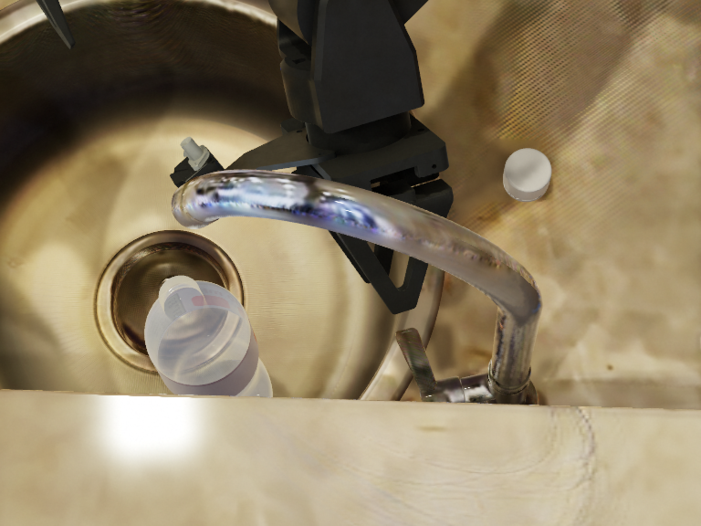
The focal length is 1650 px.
**Question:** What's the distance to the clear plastic bottle at (213, 356) from the camera position in metres?
**Answer:** 1.04 metres

**Question:** Looking at this photo, what's the depth of the metal tap lever at (424, 377) in metres?
**Answer:** 0.99 metres

**Question:** Depth reading at the chrome tap spout at (445, 248) in metres?
**Answer:** 0.75 metres

**Question:** Estimate depth: the spot at pixel (360, 85). Report lengths in metres.
**Answer:** 0.85 metres

